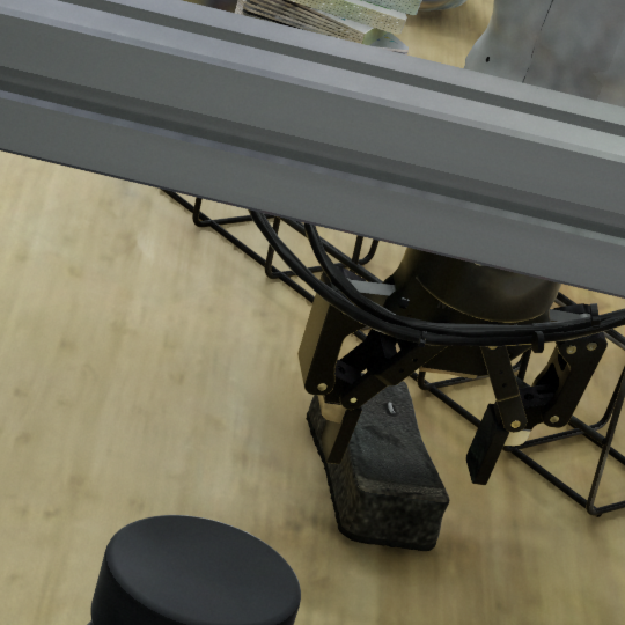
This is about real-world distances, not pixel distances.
* **Euclidean distance point (x=410, y=530) to point (x=479, y=30):** 82 centimetres
* **point (x=479, y=30) depth value:** 198 centimetres
* **range point (x=538, y=573) to point (x=373, y=446):** 11 centimetres
* **more distant: point (x=51, y=249) or point (x=192, y=595):** point (x=51, y=249)
